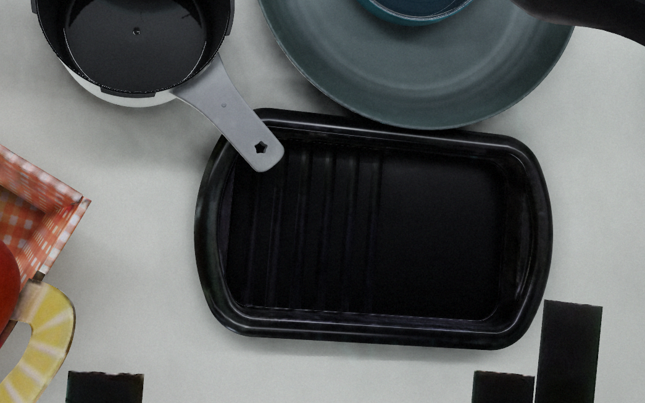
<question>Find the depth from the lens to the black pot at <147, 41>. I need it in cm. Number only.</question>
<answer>52.6</answer>
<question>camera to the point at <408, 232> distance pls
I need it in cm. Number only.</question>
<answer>56.5</answer>
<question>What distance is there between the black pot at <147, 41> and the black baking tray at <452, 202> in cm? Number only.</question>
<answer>25.0</answer>
